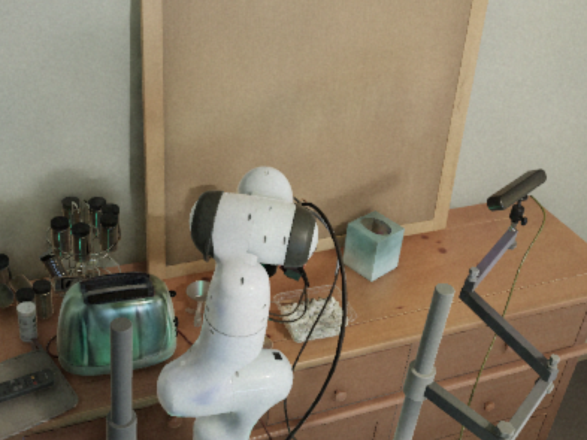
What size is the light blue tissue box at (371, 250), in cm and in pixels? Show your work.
True size ≈ 18.5 cm
Opposite edges: (366, 278), (379, 213)
Apparent size = √((379 − 366)² + (278 − 213)²) = 66 px
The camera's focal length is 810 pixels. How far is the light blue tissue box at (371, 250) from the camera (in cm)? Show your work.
Distance from the camera = focal length × true size ÷ apparent size = 810 × 18.5 ÷ 66 = 227.0 cm
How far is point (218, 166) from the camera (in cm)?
203.6
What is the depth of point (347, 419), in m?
2.217
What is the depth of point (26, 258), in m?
2.069
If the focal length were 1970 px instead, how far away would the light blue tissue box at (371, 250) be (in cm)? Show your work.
Distance from the camera = focal length × true size ÷ apparent size = 1970 × 18.5 ÷ 66 = 552.2 cm
